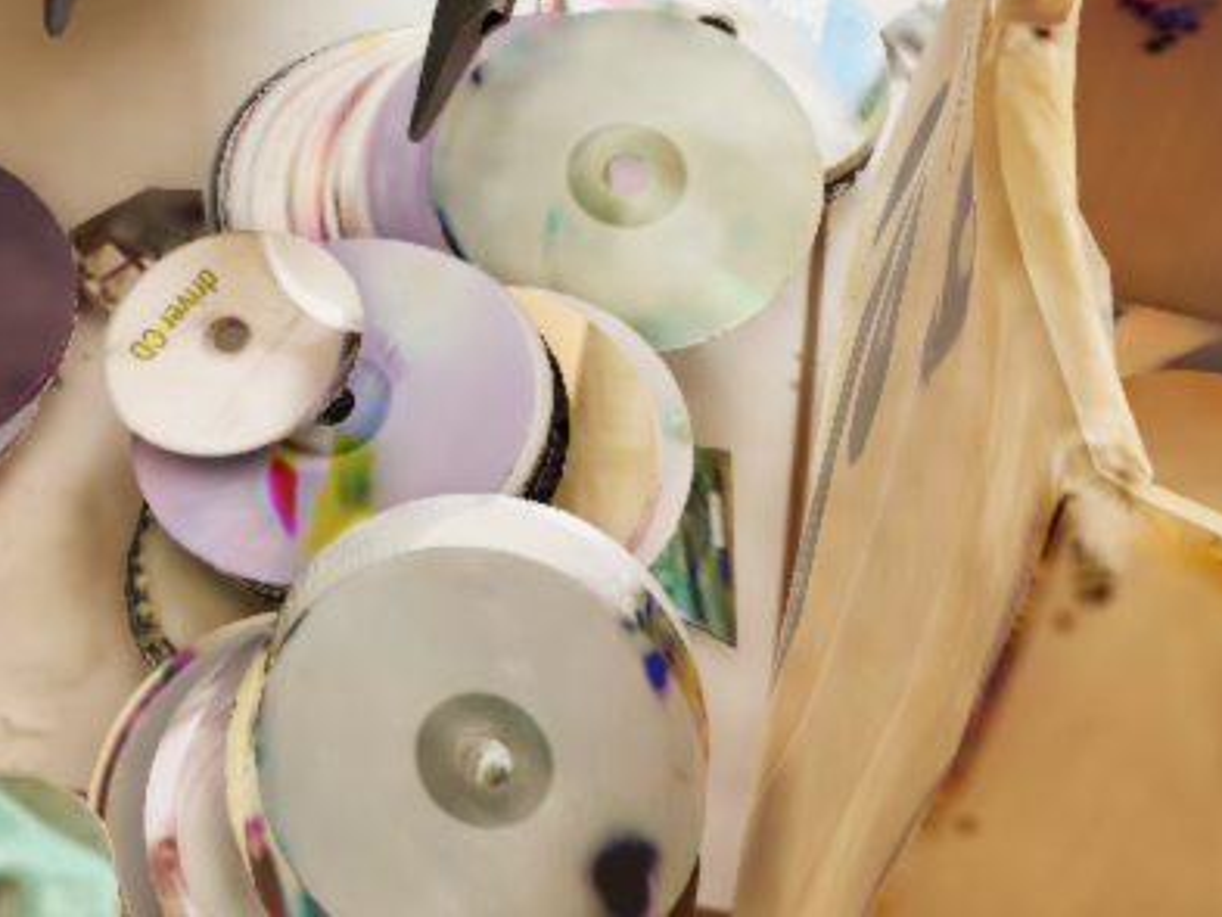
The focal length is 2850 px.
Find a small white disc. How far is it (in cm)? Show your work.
Position in the image: (262, 278)
Edges: (109, 403), (351, 282)
Size in the image = √((351 - 109)² + (403 - 282)²) = 271 px
Real size ≈ 8.0 cm
Depth = focal length · real size / size in the image = 2850 · 8.0 / 271 = 84.1 cm
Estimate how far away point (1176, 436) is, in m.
0.826
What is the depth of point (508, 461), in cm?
80.0
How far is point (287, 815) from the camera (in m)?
0.709
